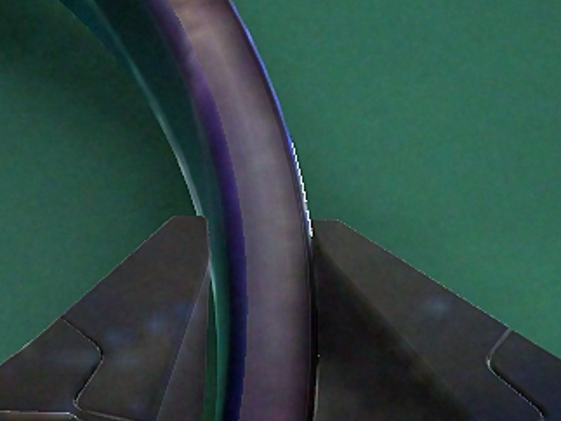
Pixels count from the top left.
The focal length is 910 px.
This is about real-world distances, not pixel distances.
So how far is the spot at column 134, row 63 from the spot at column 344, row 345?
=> 6.1 cm
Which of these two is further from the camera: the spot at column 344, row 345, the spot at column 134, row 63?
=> The spot at column 134, row 63
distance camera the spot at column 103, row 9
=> 12.8 cm
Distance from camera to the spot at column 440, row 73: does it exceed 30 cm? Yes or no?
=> No
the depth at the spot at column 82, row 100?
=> 14.9 cm
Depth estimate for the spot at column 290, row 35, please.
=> 16.0 cm
